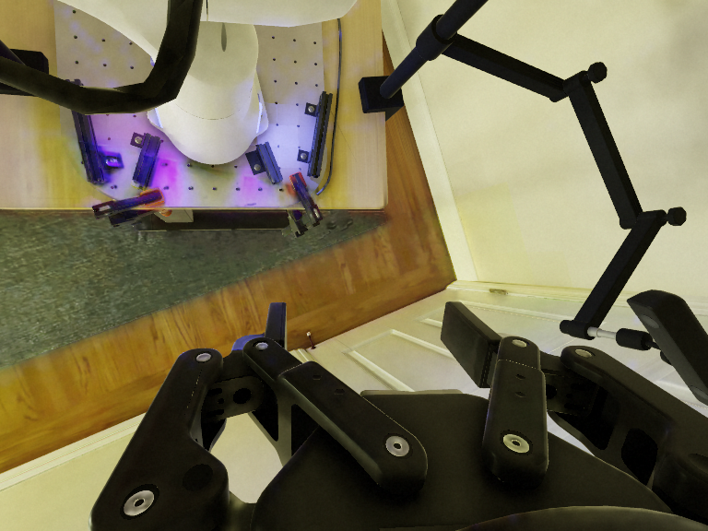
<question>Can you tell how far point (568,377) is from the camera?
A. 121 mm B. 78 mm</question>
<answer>A</answer>
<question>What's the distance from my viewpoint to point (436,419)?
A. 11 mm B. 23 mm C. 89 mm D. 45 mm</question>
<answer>C</answer>
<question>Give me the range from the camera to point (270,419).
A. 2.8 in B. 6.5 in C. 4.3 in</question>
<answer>C</answer>
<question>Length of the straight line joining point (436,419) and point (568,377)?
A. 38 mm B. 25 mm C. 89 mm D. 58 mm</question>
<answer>D</answer>
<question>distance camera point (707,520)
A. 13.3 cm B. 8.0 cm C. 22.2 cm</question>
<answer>B</answer>
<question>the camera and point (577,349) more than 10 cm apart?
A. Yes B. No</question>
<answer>A</answer>
